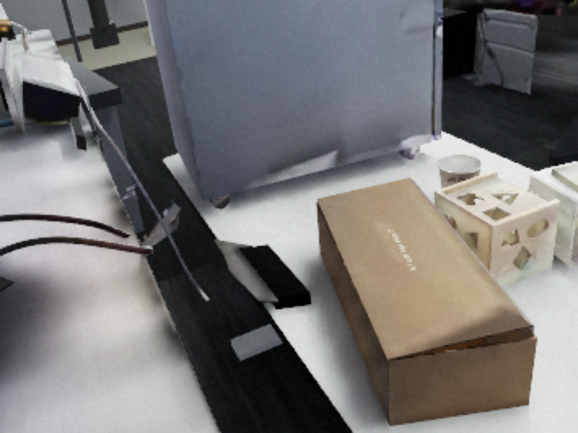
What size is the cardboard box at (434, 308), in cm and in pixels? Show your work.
Physical size ≈ 42.0 cm
Endpoints: (384, 184), (476, 413)
Size in the image = √((476 − 384)² + (413 − 184)²) = 247 px
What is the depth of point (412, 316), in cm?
73.2
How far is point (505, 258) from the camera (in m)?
0.91
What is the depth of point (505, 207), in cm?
93.2
